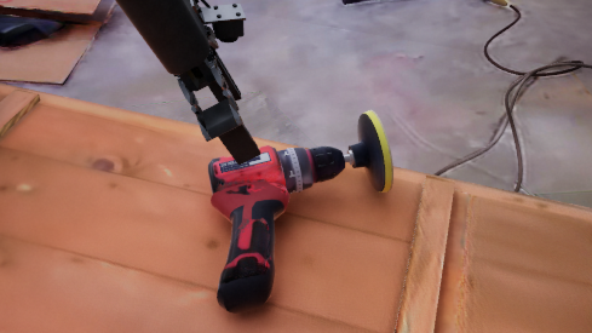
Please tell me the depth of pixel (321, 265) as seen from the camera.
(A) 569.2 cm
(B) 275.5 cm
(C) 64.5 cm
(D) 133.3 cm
C
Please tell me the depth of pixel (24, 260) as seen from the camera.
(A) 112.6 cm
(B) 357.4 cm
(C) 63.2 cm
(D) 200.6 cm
C
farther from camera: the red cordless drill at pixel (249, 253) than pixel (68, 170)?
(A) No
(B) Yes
A
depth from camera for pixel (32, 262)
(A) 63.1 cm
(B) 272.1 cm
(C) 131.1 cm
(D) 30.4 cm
A
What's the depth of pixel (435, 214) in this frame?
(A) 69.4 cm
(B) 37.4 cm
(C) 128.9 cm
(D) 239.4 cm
A
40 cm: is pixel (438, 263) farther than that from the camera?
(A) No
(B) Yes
B
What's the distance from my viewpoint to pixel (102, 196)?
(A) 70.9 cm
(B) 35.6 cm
A
